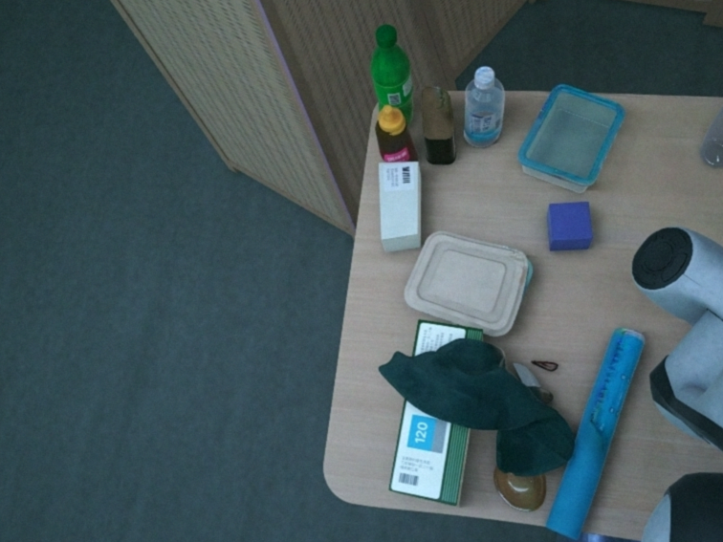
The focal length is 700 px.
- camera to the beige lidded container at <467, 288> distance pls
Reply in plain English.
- The beige lidded container at <467, 288> sits 103.7cm from the camera.
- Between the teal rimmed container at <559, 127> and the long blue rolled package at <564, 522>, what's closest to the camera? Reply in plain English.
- Between the teal rimmed container at <559, 127> and the long blue rolled package at <564, 522>, the one more in the foreground is the long blue rolled package.
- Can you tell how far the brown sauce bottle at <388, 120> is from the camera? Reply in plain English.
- The camera is separated from the brown sauce bottle at <388, 120> by 105.3cm.
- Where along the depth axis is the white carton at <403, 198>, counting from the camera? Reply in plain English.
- Along the camera's viewing axis, the white carton at <403, 198> is 109.7cm out.
